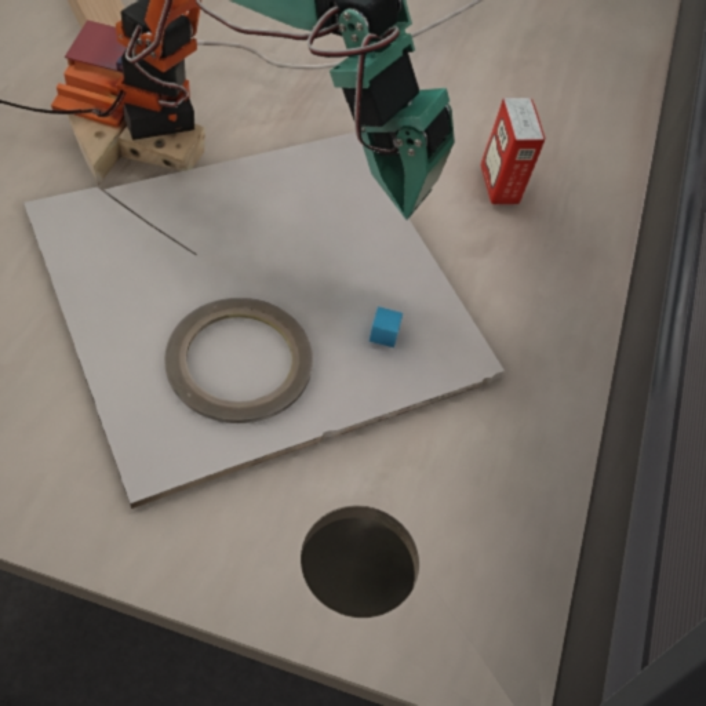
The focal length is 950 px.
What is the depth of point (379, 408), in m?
0.688
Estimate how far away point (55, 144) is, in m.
0.815
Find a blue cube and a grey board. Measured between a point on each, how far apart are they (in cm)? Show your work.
Blue cube: pixel (385, 337), depth ≈ 71.1 cm
Grey board: pixel (124, 299), depth ≈ 71.8 cm
Gap in the image plane ≈ 19.9 cm
Depth gap = 71.8 - 71.1 = 0.7 cm
Straight-line distance = √(gap in the image plane² + depth gap²) = √(19.9² + 0.7²) = 19.9 cm
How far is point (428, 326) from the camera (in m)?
0.736
